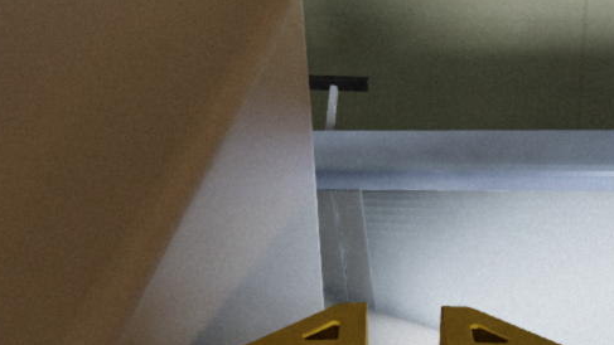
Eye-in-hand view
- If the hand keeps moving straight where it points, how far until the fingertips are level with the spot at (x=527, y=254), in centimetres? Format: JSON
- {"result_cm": 12.3}
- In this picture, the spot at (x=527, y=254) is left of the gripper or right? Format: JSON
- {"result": "right"}
